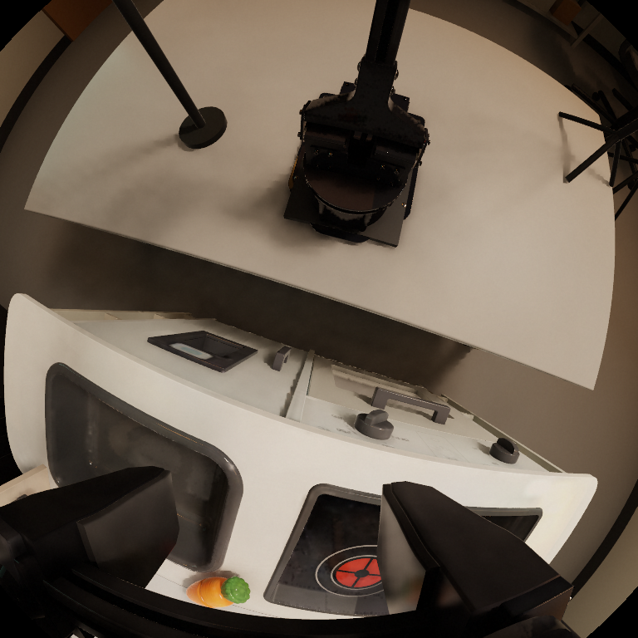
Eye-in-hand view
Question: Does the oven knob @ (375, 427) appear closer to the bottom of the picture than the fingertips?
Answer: No.

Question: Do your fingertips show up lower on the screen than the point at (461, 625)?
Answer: No.

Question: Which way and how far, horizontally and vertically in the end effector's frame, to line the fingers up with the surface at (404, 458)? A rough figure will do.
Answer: Right by 0.08 m and down by 0.04 m.

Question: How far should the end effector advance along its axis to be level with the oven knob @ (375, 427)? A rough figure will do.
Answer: About 0.19 m.

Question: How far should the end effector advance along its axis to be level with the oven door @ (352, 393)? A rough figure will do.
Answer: About 0.36 m.

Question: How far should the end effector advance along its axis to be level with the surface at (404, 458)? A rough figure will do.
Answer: About 0.15 m.

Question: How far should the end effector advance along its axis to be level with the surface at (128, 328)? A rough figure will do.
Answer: About 0.26 m.

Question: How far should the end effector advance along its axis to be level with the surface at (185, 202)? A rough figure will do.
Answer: About 0.23 m.

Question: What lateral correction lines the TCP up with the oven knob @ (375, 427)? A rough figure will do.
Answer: Right by 0.07 m.

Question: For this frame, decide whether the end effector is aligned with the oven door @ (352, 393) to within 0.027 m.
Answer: No.

